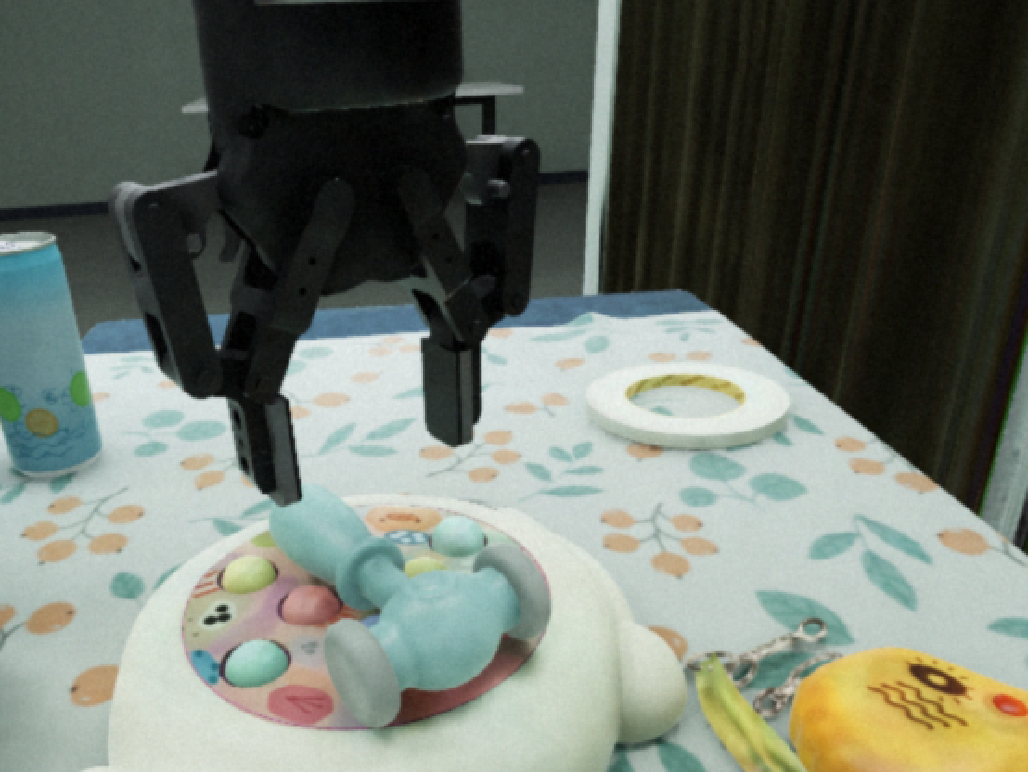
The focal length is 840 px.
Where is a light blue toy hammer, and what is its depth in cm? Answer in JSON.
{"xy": [435, 628], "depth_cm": 25.7}
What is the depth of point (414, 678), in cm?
25.9
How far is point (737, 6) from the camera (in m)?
0.901
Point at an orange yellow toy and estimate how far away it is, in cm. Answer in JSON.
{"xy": [943, 765], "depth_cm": 25.5}
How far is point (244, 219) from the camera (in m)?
0.236
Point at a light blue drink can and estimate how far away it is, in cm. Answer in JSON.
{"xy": [8, 307], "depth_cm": 48.3}
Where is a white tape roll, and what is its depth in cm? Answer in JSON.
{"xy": [646, 429], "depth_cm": 53.1}
